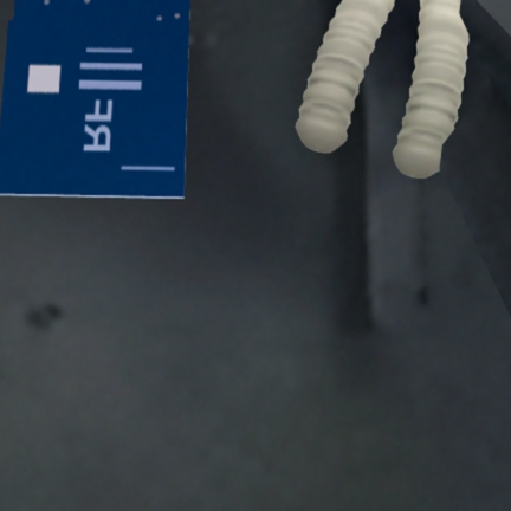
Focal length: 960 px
[request] In the camera's picture, would you move the gripper up or down to point at point (392,502)?
[reply] down
[request] how far do the fingers have to go forward to get to point (51,478)
[reply] 2.8 centimetres
[request] What is the depth value of point (392,502)?
[reply] 17.5 centimetres
[request] Align with point (51,478): left or right?
[reply] left
[request] Point (392,502) sits on which side of the fingers, left or right?
[reply] right
[request] how far is the hand from point (155,445) at the finger tips
[reply] 8.8 centimetres
